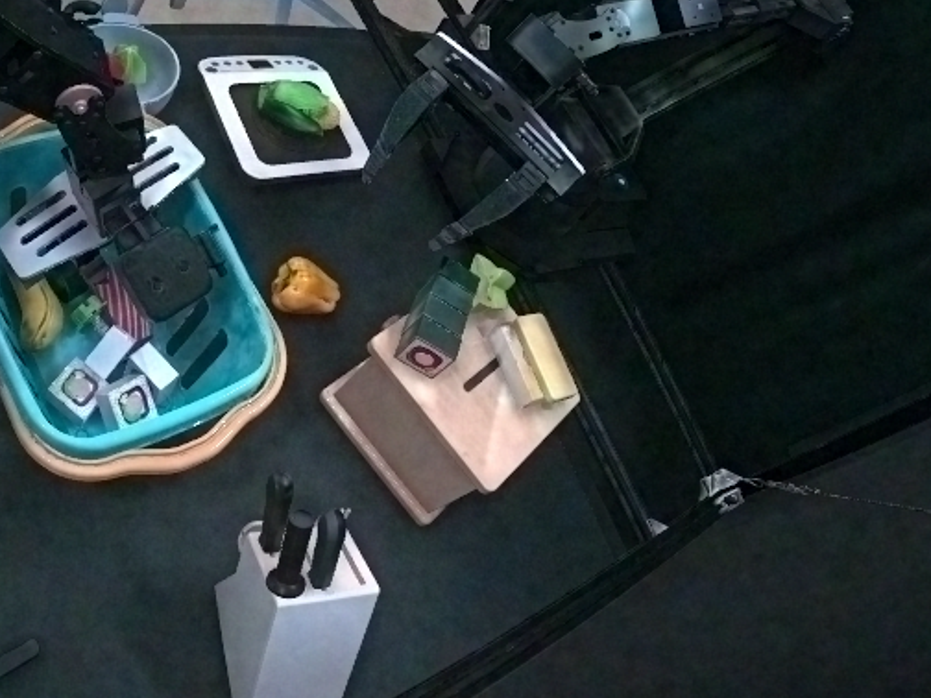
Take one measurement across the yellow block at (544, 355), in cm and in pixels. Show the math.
Physical size: about 7.8 cm
Opposite edges: (526, 315), (564, 400)
Size in the image = sqrt((564 - 526)^2 + (400 - 315)^2) = 93 px
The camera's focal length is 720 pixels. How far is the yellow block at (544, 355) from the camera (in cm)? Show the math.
Distance = focal length * physical size / size in the image = 720 * 7.8 / 93 = 60.4 cm
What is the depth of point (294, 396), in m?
0.61
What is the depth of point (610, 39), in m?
0.50
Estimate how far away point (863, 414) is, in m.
0.70
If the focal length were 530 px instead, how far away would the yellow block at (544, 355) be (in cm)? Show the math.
Distance = focal length * physical size / size in the image = 530 * 7.8 / 93 = 44.5 cm
